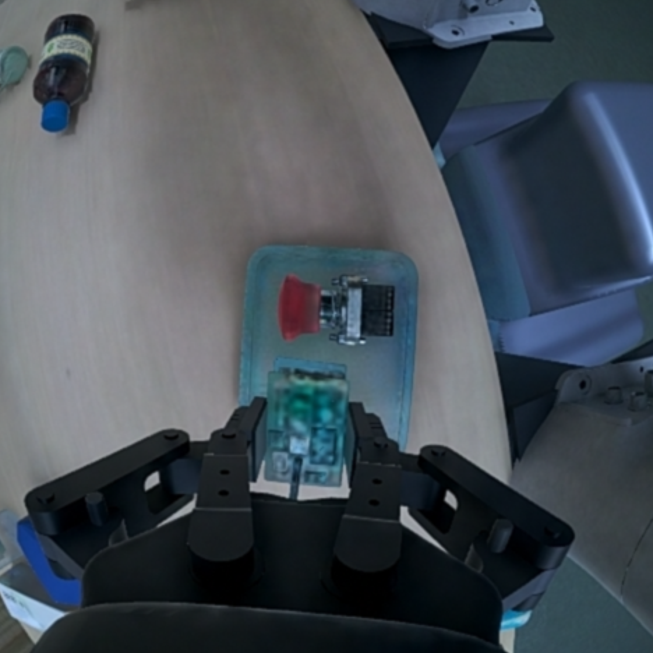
Lining my fingers up with the dark cola bottle at 67,55 takes a sideways move of 0.247 metres left.
In the gripper's forward direction, the gap from the tips to the dark cola bottle at 67,55 measures 0.123 metres.
